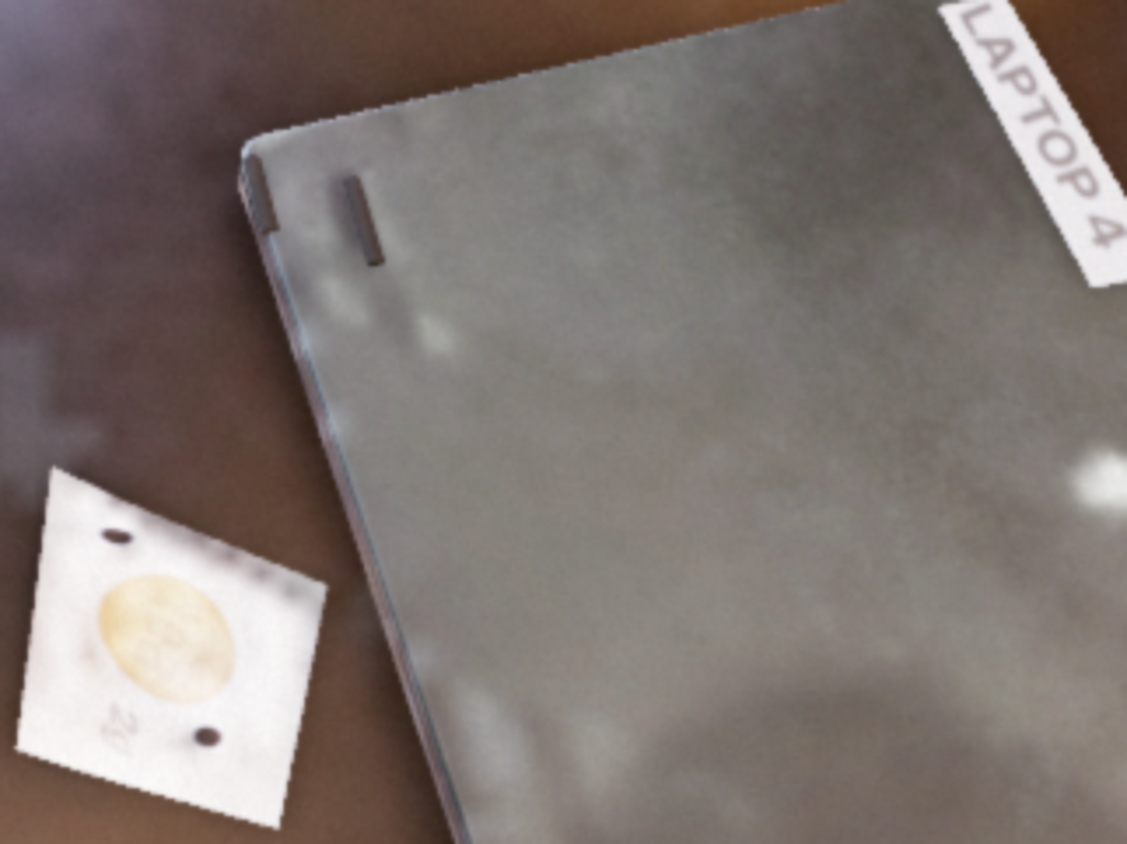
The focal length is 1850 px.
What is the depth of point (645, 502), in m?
0.580
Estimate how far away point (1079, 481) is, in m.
0.594
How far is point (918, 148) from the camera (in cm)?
64.3
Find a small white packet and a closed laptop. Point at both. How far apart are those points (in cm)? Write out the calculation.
Small white packet: at (222, 646), depth ~ 57.2 cm
Closed laptop: at (862, 744), depth ~ 55.3 cm
Difference across the image ~ 19.4 cm
Depth difference = 57.2 - 55.3 = 1.9 cm
Total distance = sqrt(difference across the image**2 + depth difference**2) = sqrt(19.4**2 + 1.9**2) = 19.5 cm
